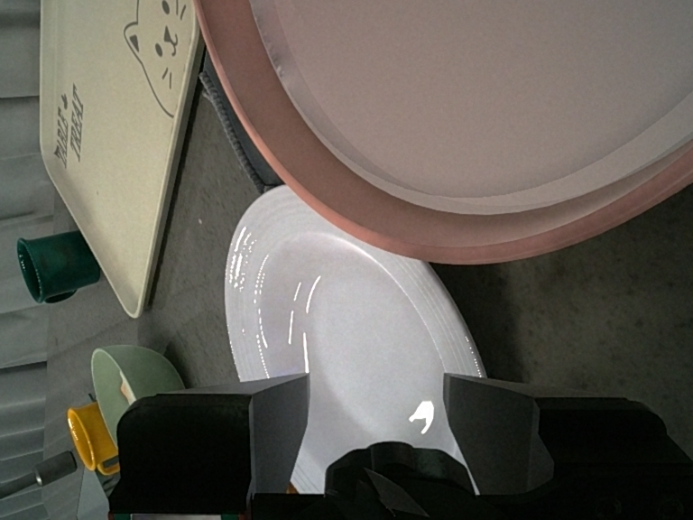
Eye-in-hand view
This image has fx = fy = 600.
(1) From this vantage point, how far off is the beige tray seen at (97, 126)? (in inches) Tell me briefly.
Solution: 23.5 inches or so.
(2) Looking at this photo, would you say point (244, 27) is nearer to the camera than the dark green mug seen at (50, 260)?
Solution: yes
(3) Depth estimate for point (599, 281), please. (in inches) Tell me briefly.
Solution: About 9.4 inches.
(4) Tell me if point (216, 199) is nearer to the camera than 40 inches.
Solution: yes
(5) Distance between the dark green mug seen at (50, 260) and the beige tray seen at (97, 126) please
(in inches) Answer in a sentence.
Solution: That's roughly 7.1 inches.
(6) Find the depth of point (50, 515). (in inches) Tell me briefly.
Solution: Roughly 63.5 inches.
